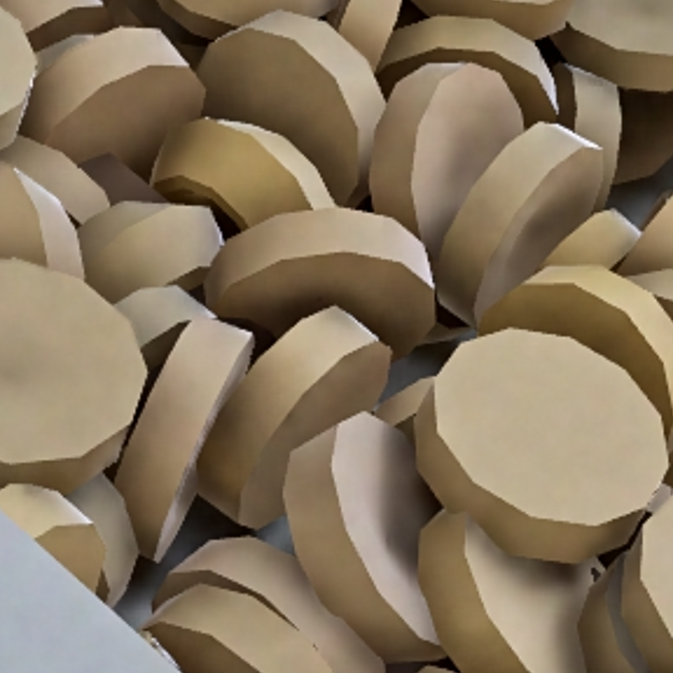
depth at point (29, 618) ... 18.1 centimeters
camera depth of point (445, 10) ... 39.0 centimeters
depth at point (503, 426) ... 31.8 centimeters
